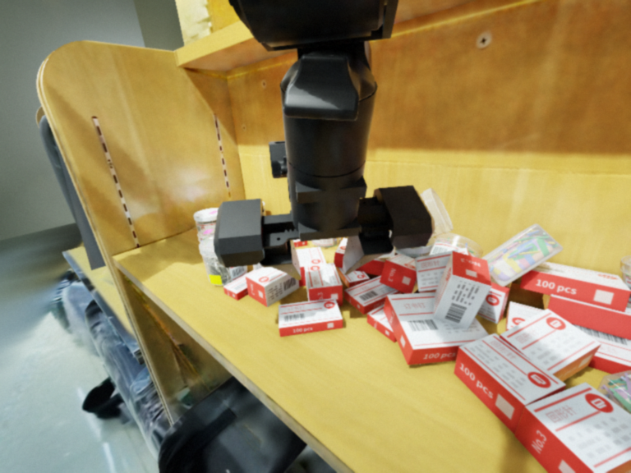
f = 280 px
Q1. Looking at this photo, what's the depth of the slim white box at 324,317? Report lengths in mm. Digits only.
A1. 280

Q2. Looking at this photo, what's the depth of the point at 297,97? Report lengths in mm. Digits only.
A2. 129

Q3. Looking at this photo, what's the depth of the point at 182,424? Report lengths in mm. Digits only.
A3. 533

